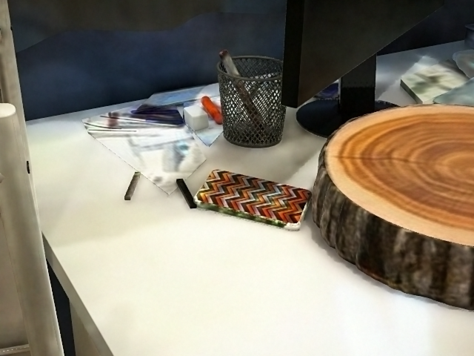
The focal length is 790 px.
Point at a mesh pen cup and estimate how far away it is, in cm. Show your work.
Position in the image: (246, 130)
Opposite edges: (248, 55), (255, 148)
Size in the image = √((255 - 248)² + (148 - 55)²) = 93 px
Physical size ≈ 13.1 cm
Distance = focal length · physical size / size in the image = 790 · 13.1 / 93 = 111.3 cm
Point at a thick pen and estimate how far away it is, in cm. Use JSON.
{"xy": [231, 71], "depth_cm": 104.8}
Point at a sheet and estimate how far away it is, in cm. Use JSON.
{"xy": [132, 132], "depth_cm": 108.7}
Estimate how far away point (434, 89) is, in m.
1.208
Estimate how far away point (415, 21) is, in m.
1.194
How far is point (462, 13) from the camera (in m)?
1.451
